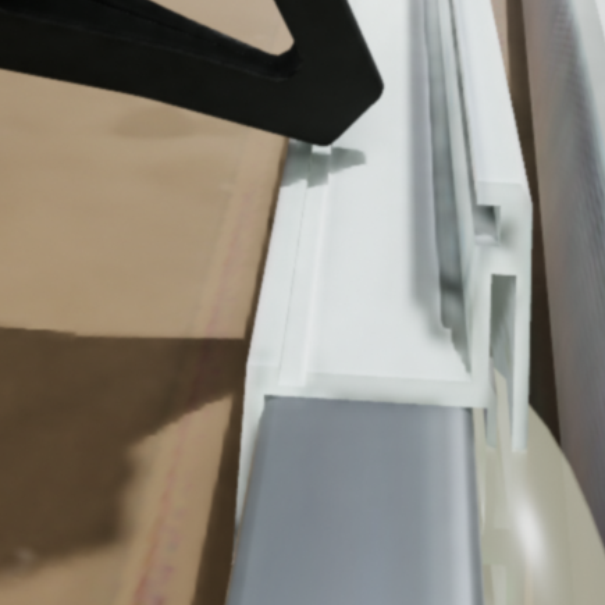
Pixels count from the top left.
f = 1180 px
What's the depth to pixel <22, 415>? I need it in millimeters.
Around 190 mm.
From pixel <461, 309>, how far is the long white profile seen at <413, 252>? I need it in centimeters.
Estimated: 1.6 cm.
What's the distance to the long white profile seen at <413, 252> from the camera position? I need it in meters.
About 0.170 m from the camera.
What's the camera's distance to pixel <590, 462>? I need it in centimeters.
That's 16.2 cm.
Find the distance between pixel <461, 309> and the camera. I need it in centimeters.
I'd estimate 15.8 cm.
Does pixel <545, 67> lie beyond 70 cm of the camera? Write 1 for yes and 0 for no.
0
